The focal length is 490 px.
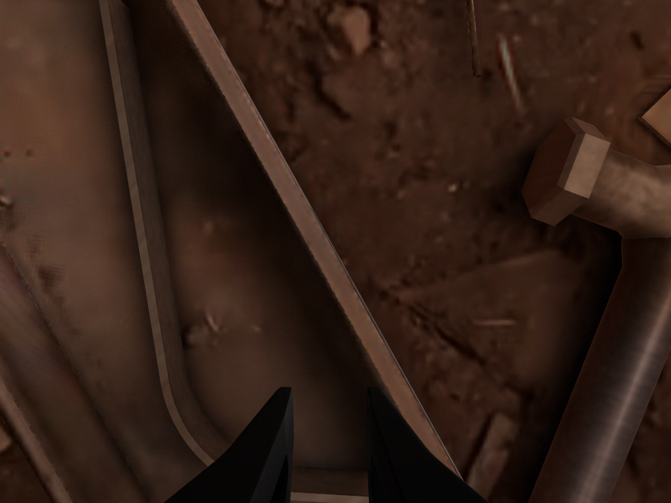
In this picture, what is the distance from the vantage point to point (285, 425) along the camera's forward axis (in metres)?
0.10

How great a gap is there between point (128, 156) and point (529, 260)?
0.16 metres

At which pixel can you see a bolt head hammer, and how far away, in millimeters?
(601, 413), 173 millimeters

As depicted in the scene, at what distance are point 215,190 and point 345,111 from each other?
0.06 m

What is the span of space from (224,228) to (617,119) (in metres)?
0.16

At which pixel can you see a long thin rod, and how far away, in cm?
(474,55), 18.0 cm

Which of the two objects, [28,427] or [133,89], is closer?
[28,427]

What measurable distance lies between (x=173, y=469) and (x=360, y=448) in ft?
0.24

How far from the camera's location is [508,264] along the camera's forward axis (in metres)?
0.20

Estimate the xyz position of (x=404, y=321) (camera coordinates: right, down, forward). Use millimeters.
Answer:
(28, 29, 198)

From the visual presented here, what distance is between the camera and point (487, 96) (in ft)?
0.64

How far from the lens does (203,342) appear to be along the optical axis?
0.630 feet

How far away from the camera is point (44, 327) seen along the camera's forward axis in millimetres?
189

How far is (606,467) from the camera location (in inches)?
6.77

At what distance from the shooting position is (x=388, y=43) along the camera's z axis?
19.5 cm

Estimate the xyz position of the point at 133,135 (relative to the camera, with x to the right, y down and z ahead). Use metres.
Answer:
(-0.072, -0.041, 0.173)

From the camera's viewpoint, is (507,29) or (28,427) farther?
(507,29)

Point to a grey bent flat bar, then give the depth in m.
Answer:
[159,312], 0.173 m

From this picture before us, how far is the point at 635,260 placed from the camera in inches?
6.94
